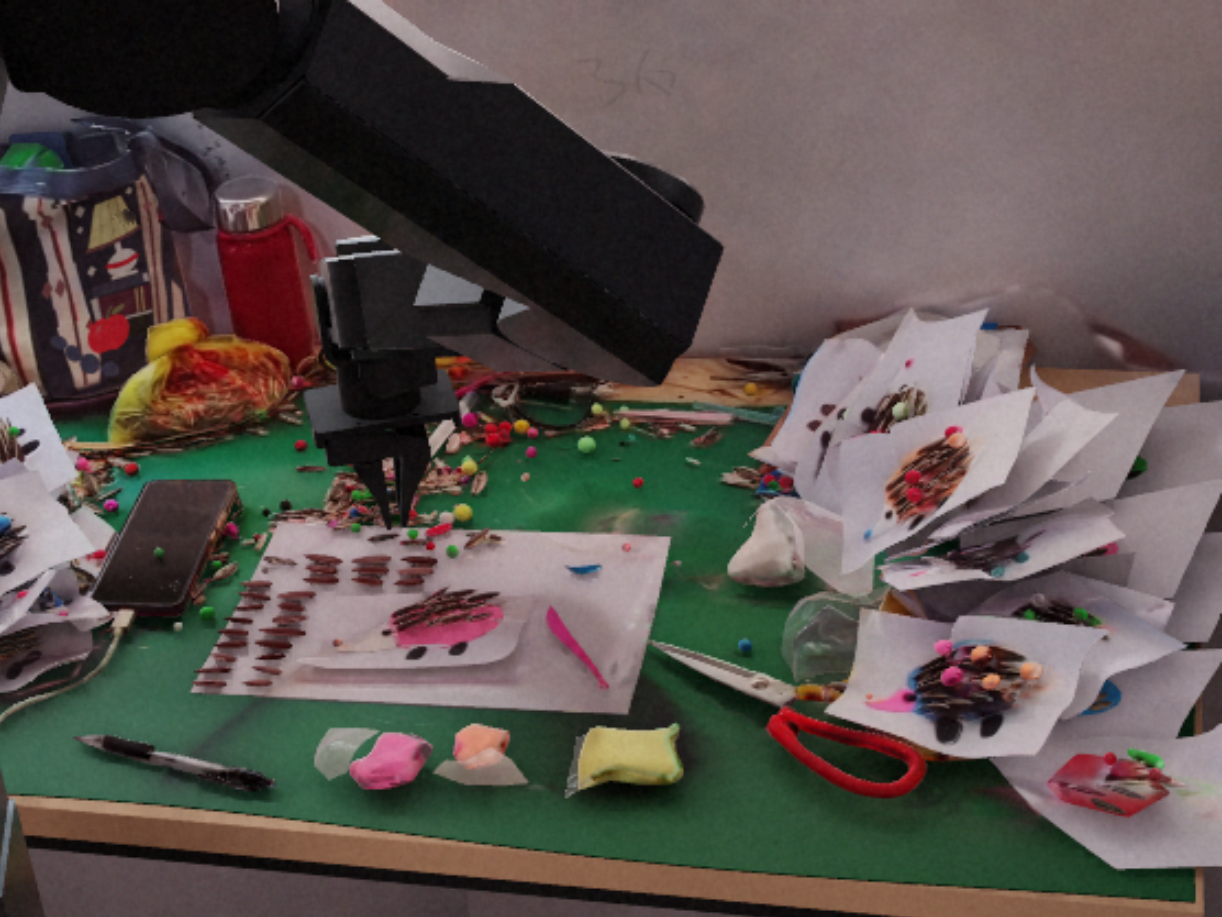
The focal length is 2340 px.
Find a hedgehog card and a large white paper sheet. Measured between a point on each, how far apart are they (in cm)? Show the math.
Hedgehog card: at (943, 665), depth ≈ 147.8 cm
Large white paper sheet: at (618, 636), depth ≈ 160.7 cm
Difference in the image plane ≈ 20.0 cm
Depth difference = 160.7 - 147.8 = 12.9 cm
Distance = √(difference in the image plane² + depth difference²) = √(20.0² + 12.9²) = 23.8 cm
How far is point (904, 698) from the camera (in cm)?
147.8
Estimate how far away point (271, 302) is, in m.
1.933
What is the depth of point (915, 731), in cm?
145.1
